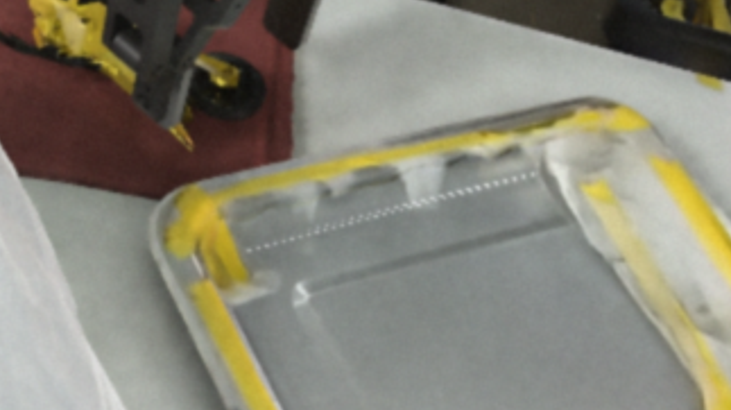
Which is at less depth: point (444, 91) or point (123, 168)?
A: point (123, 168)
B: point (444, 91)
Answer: A
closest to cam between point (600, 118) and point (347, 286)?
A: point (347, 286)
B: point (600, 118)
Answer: A
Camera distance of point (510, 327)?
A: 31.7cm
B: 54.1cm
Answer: B
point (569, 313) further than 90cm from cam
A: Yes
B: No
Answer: B
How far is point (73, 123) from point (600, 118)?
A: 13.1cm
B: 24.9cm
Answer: B
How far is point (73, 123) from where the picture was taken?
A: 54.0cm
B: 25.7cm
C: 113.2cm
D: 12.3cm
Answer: A
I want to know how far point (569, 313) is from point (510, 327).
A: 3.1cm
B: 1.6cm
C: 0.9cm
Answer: A
